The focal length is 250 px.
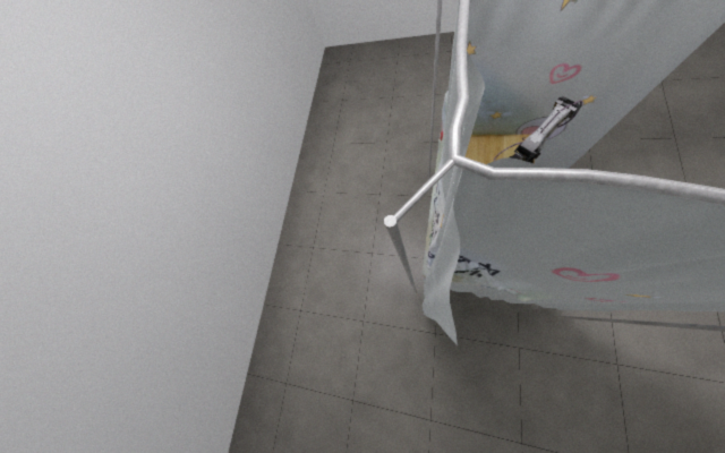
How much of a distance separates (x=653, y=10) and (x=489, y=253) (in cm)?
104.4

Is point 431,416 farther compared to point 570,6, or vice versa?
point 431,416

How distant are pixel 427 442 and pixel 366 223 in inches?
69.40

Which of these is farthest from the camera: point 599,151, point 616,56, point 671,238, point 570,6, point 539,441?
point 599,151

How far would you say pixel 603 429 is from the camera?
1.622 metres

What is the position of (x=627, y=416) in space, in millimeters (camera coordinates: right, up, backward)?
(1720, -1234, -1617)

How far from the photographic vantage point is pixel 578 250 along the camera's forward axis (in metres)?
0.581

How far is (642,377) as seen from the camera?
65.17 inches

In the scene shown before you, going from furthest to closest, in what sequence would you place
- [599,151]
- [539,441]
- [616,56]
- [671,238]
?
[599,151] > [539,441] > [616,56] > [671,238]

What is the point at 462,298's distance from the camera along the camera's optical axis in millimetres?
2036

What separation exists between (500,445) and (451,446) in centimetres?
32.5

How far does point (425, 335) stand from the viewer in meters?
2.014

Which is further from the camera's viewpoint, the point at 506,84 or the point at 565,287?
the point at 506,84

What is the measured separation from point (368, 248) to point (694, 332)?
2.327 metres

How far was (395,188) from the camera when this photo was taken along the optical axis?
246.3 centimetres

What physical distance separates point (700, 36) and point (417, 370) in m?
2.275

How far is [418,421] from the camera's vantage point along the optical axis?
185.2 cm

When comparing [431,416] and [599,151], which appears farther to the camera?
[599,151]

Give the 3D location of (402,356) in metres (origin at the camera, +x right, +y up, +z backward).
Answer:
(0.325, -1.047, -2.006)

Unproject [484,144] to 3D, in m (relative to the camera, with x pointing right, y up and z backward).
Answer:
(0.788, 0.532, -1.609)

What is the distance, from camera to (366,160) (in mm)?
2637

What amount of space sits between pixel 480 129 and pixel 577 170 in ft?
4.784

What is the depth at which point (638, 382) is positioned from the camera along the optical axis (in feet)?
5.425
